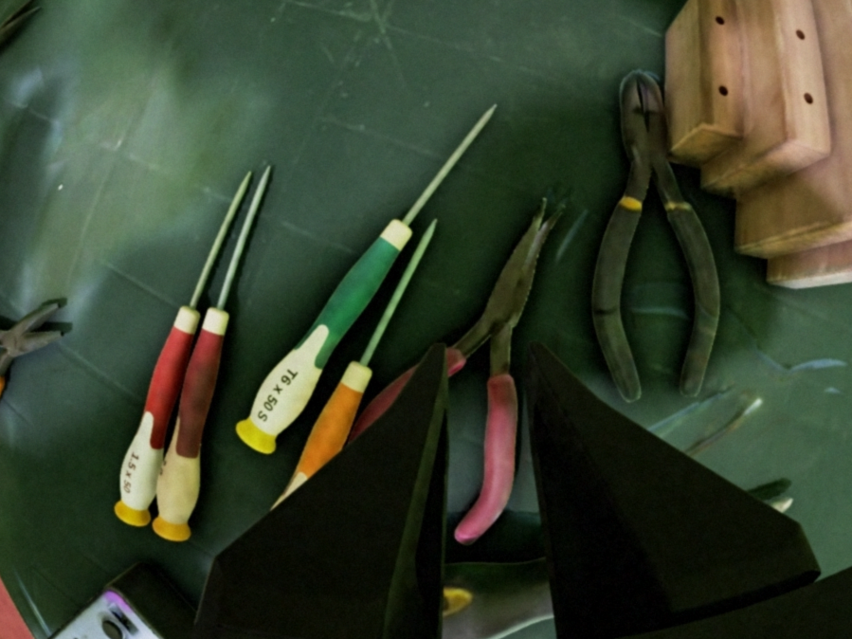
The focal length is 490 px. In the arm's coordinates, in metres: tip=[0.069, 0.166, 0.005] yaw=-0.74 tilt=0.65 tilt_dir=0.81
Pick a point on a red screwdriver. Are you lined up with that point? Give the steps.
Red screwdriver: pixel (203, 362)
Where the gripper would land if lowered straight down: (480, 350)
Error right in the image: about -0.090 m
Error up in the image: about -0.004 m
Image right, in the arm's axes = (cos(yaw), sin(yaw)) = (cos(-0.74), sin(-0.74)) = (0.738, -0.674)
Image up, in the arm's axes = (-sin(yaw), cos(yaw)) = (0.674, 0.738)
Move = error right * image right + error up * image up = -0.090 * (0.738, -0.674) + (-0.004) * (0.674, 0.738) = (-0.069, 0.058) m
Goal = tip + move = (0.069, 0.166) + (-0.069, 0.058) = (0.000, 0.224) m
Distance to move = sqrt((-0.069)^2 + 0.058^2) = 0.090 m
Lined up (within 0.02 m)? 0.090 >= 0.02, so no
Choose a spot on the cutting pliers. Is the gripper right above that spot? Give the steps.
Cutting pliers: pixel (688, 228)
Where the gripper would land if lowered straight down: (480, 350)
Error right in the image: about 0.070 m
Error up in the image: about 0.036 m
Image right, in the arm's axes = (cos(yaw), sin(yaw)) = (cos(-0.74), sin(-0.74)) = (0.738, -0.674)
Image up, in the arm's axes = (-sin(yaw), cos(yaw)) = (0.674, 0.738)
Move = error right * image right + error up * image up = 0.070 * (0.738, -0.674) + 0.036 * (0.674, 0.738) = (0.076, -0.021) m
Goal = tip + move = (0.069, 0.166) + (0.076, -0.021) = (0.145, 0.145) m
Distance to move = sqrt(0.076^2 + (-0.021)^2) = 0.079 m
Lined up (within 0.02 m)? 0.079 >= 0.02, so no
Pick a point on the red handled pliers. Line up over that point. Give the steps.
Red handled pliers: pixel (518, 285)
Where the gripper would land if lowered straight down: (480, 350)
Error right in the image: about 0.012 m
Error up in the image: about 0.021 m
Image right, in the arm's axes = (cos(yaw), sin(yaw)) = (cos(-0.74), sin(-0.74)) = (0.738, -0.674)
Image up, in the arm's axes = (-sin(yaw), cos(yaw)) = (0.674, 0.738)
Move = error right * image right + error up * image up = 0.012 * (0.738, -0.674) + 0.021 * (0.674, 0.738) = (0.023, 0.007) m
Goal = tip + move = (0.069, 0.166) + (0.023, 0.007) = (0.092, 0.173) m
Distance to move = sqrt(0.023^2 + 0.007^2) = 0.024 m
Lined up already (within 0.02 m)? 0.024 >= 0.02, so no
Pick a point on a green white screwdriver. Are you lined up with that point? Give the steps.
Green white screwdriver: pixel (281, 384)
Where the gripper would land if lowered straight down: (480, 350)
Error right in the image: about -0.060 m
Error up in the image: about -0.009 m
Image right, in the arm's axes = (cos(yaw), sin(yaw)) = (cos(-0.74), sin(-0.74)) = (0.738, -0.674)
Image up, in the arm's axes = (-sin(yaw), cos(yaw)) = (0.674, 0.738)
Move = error right * image right + error up * image up = -0.060 * (0.738, -0.674) + (-0.009) * (0.674, 0.738) = (-0.050, 0.034) m
Goal = tip + move = (0.069, 0.166) + (-0.050, 0.034) = (0.019, 0.200) m
Distance to move = sqrt((-0.050)^2 + 0.034^2) = 0.060 m
Lined up (within 0.02 m)? 0.060 >= 0.02, so no
